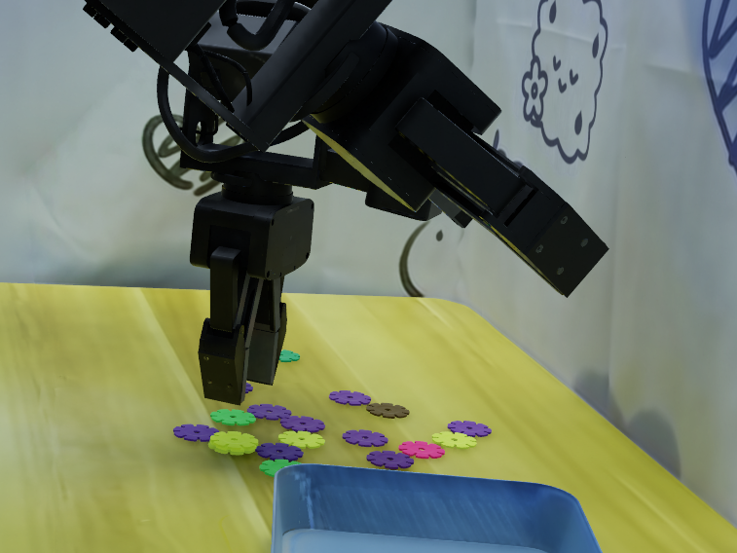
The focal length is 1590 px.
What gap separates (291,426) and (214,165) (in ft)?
0.700

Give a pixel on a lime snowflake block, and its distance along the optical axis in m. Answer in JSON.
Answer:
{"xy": [220, 437], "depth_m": 1.082}

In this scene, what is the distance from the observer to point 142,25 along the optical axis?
0.598 metres

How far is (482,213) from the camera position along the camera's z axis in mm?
611

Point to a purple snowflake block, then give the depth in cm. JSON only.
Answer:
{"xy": [382, 459], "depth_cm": 108.9}

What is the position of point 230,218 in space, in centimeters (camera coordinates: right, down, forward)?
(-8.8, -3.7, 101.1)

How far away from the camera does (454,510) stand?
959 mm

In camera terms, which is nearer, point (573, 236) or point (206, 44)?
point (573, 236)

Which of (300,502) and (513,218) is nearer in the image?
(513,218)

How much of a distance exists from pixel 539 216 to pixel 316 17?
123 mm

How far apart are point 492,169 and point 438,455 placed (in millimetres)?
525

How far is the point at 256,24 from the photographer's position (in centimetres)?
101.8

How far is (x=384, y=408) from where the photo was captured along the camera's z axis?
1198 mm

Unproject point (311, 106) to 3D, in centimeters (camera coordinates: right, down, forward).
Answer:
(-2.3, -6.7, 62.8)

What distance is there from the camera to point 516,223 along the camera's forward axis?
0.610 m

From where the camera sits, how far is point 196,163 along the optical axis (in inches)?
40.64

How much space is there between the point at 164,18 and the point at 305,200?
0.459m

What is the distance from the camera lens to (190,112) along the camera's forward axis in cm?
102.9
